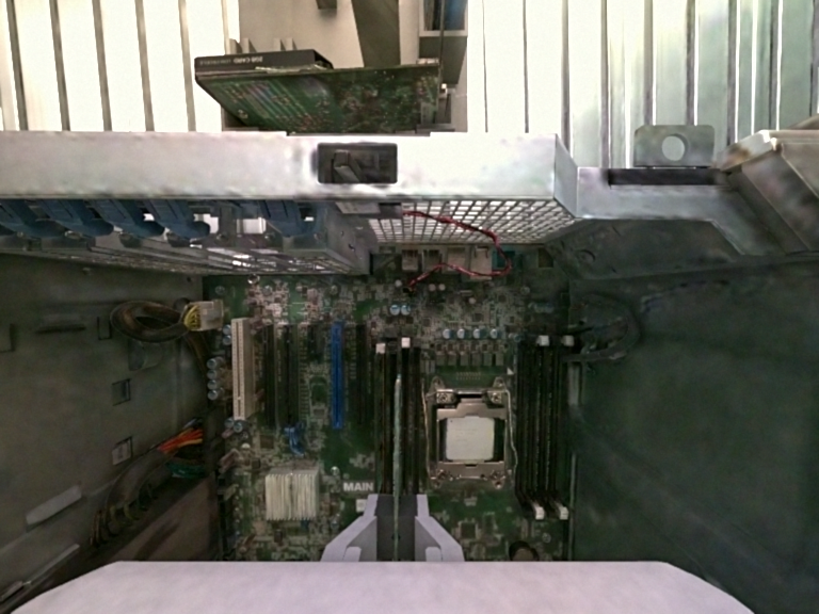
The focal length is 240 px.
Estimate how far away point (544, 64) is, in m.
0.227
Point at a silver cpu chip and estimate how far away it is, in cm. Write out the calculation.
Pixel: (461, 447)
Opposite edges: (469, 413), (469, 464)
Size in the image = 464 − 413 = 51 px
Actual size ≈ 4.7 cm
Depth = focal length × actual size / size in the image = 240 × 4.7 / 51 = 22.1 cm
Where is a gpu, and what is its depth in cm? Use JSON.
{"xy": [395, 91], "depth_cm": 15.4}
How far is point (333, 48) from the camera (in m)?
0.217
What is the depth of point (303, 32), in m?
0.216
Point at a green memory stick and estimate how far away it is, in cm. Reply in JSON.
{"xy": [397, 394], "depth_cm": 11.4}
